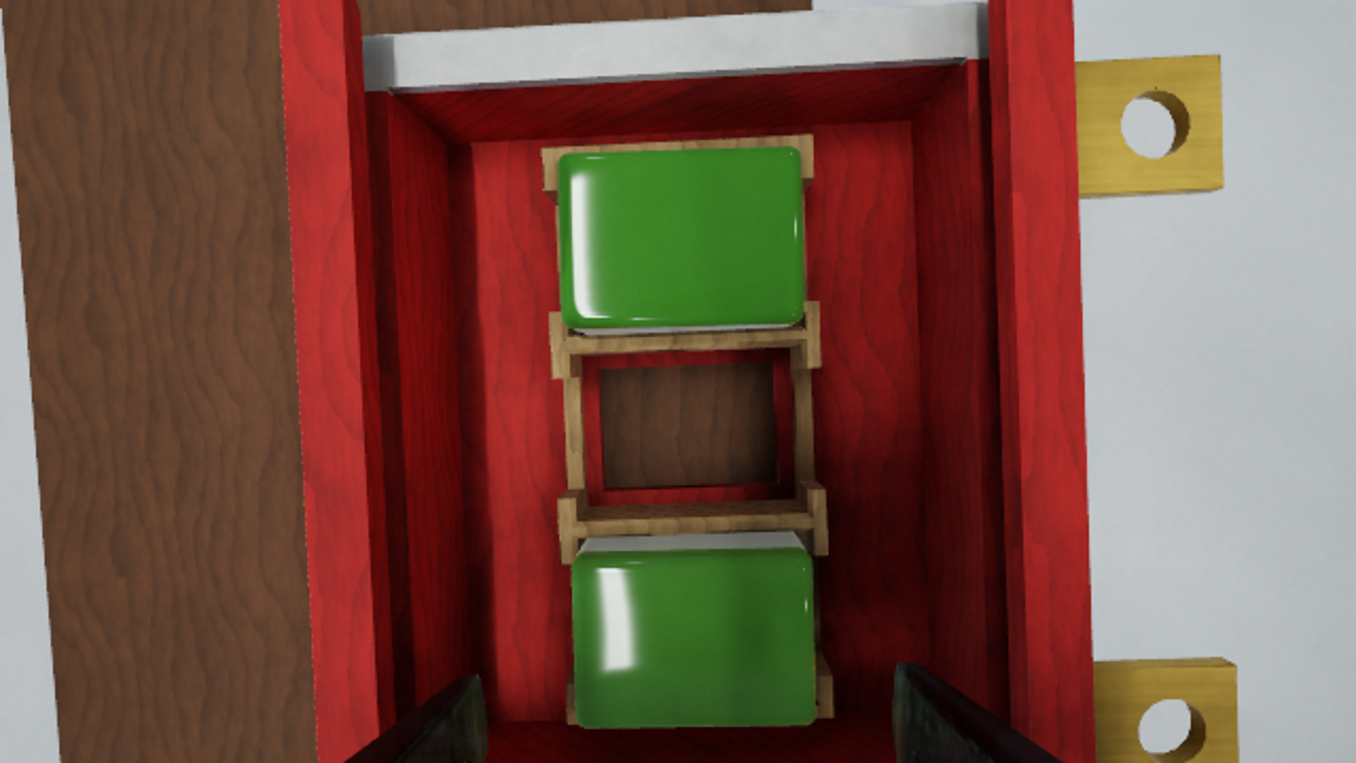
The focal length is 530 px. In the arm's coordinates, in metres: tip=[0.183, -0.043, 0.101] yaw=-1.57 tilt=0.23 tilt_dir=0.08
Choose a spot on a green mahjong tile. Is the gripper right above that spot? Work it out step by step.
Green mahjong tile: pixel (736, 662)
Spot straight below the gripper: (685, 631)
Offset right in the picture ≈ 0.011 m
Offset up in the picture ≈ -0.006 m
Picture right, in the arm's axes = (cos(yaw), sin(yaw)) = (cos(-1.57), sin(-1.57)) = (0.001, -1.000)
Picture up, in the arm's axes = (-sin(yaw), cos(yaw)) = (1.000, 0.001)
Move = offset right · picture right + offset up · picture up = 0.011 · (0.001, -1.000) + (-0.006) · (1.000, 0.001) = (-0.006, -0.011) m
Goal = tip + move = (0.183, -0.043) + (-0.006, -0.011) = (0.177, -0.054) m
Length of the move = √((-0.006)² + (-0.011)²) = 0.013 m
Lined up (within 0.02 m)? 0.013 < 0.02, so yes
